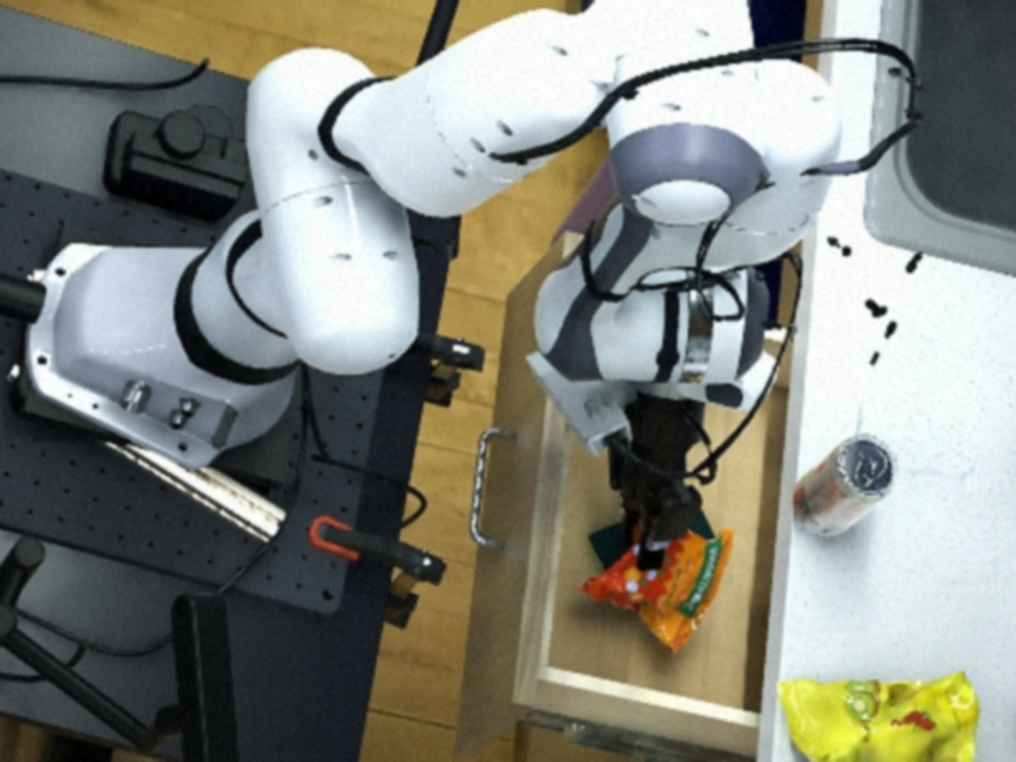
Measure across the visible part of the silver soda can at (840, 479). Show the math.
True size ≈ 5.7 cm
Edges: (823, 458), (867, 511)
Size in the image = √((867 − 823)² + (511 − 458)²) = 69 px
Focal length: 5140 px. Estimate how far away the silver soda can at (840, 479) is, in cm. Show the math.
Depth = focal length × true size / size in the image = 5140 × 5.7 / 69 = 424.6 cm
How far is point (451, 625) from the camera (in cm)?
510.6
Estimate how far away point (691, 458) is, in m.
4.459
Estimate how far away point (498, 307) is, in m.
5.250
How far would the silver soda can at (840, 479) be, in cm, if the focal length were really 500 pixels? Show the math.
Depth = focal length × true size / size in the image = 500 × 5.7 / 69 = 41.3 cm
